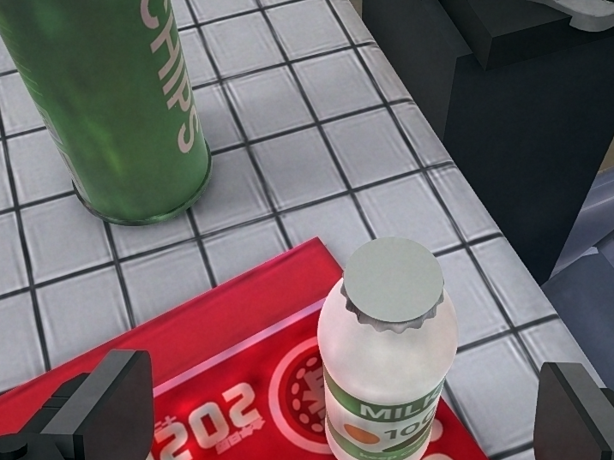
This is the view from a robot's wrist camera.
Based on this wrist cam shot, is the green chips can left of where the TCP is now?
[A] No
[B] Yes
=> B
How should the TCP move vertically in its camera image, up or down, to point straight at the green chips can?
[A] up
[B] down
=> A
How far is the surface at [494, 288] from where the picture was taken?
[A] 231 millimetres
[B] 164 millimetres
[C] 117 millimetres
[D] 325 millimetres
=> D
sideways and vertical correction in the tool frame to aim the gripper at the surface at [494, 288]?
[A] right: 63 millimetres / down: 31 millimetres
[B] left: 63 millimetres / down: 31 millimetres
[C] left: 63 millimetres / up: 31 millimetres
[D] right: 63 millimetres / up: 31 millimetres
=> A
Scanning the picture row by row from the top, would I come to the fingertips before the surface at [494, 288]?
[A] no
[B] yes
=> A
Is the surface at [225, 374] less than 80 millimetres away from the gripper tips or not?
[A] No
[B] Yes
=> A
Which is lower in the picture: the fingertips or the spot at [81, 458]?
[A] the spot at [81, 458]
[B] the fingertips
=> A
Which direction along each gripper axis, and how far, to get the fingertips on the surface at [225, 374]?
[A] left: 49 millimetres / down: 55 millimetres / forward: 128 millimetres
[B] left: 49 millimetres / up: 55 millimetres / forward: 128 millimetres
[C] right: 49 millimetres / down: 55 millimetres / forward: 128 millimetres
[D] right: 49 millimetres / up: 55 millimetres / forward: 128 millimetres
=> A
